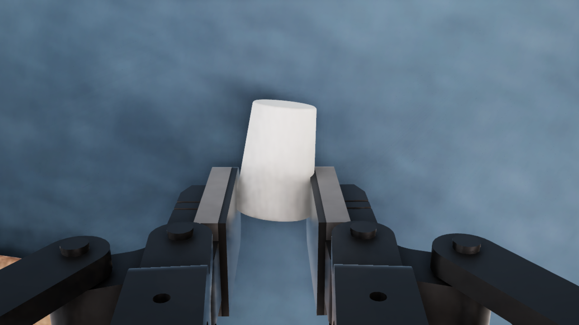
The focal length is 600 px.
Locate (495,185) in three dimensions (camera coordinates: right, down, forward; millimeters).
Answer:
(62, 7, 180)

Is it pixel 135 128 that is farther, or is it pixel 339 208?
pixel 135 128

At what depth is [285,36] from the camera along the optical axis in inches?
6.43

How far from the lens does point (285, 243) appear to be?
0.607 feet

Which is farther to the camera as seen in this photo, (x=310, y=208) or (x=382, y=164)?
(x=382, y=164)

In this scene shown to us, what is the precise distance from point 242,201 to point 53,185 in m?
0.066

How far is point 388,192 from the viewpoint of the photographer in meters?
0.180

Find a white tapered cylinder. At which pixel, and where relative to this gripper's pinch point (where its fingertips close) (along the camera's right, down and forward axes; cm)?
[263,165], offset (-0.2, -1.2, -1.2)

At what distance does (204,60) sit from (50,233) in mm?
72

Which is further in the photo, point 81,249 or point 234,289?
point 234,289

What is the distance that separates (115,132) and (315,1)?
0.068 metres

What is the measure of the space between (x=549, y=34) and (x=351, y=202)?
0.077 meters

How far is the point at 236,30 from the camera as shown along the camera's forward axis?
0.533ft

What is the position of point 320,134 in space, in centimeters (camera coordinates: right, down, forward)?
(0.9, -0.8, 17.3)

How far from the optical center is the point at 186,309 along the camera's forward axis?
8.1 cm

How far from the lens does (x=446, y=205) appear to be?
0.182 metres

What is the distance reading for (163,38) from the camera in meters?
0.163

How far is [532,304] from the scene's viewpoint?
0.091 meters
